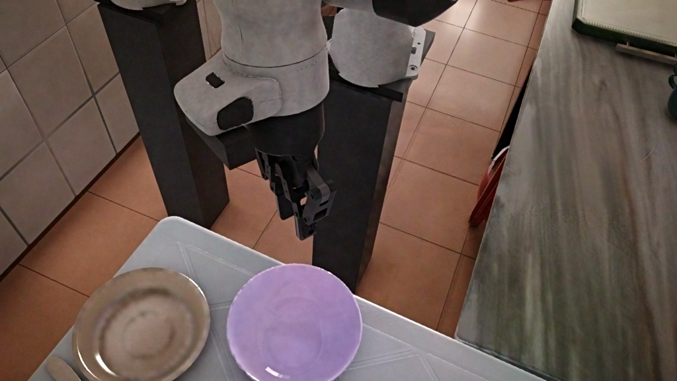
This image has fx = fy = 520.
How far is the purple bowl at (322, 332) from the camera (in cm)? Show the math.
Physical span ≈ 15.3 cm
Edges: (226, 322), (361, 322)
Apparent span = 361 − 226 = 135 px
Distance = focal length × physical span ÷ apparent span = 520 × 15.3 ÷ 135 = 58.9 cm
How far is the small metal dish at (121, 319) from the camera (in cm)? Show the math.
Physical span ≈ 15.3 cm
Edges: (74, 324), (210, 324)
Apparent span = 210 − 74 = 136 px
Distance = focal length × physical span ÷ apparent span = 520 × 15.3 ÷ 136 = 58.5 cm
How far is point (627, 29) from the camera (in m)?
1.064
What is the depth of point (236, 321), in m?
0.598
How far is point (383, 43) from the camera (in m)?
0.868
